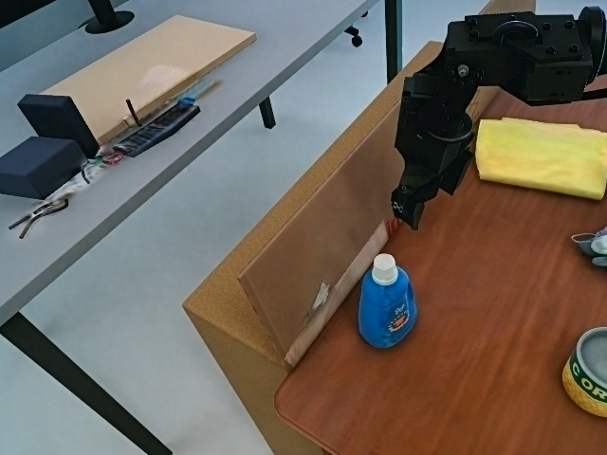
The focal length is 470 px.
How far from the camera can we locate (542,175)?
662mm

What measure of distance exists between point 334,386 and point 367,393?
0.121 ft

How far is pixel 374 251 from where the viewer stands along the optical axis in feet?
2.024

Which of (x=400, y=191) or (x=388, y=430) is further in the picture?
(x=388, y=430)

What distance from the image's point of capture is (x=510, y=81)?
0.317m

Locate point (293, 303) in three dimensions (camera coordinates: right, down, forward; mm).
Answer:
(-10, 81, 500)

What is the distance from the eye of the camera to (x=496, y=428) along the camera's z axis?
1.505 feet

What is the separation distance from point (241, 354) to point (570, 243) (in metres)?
0.449

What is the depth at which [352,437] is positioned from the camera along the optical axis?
475 mm

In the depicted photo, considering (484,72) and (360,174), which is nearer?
(484,72)

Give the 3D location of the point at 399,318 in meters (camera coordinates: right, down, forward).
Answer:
(0.103, 0.098, 0.502)

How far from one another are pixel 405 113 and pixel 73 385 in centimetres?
82.7

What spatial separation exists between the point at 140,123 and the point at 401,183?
0.714 m

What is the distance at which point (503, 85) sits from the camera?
317mm

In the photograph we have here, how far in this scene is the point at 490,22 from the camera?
0.308 meters

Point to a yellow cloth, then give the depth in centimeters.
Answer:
(558,156), 68.4 centimeters

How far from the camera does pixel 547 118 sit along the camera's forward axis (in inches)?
30.00

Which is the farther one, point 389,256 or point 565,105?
point 565,105

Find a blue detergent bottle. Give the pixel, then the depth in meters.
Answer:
[398,316], 0.497 meters
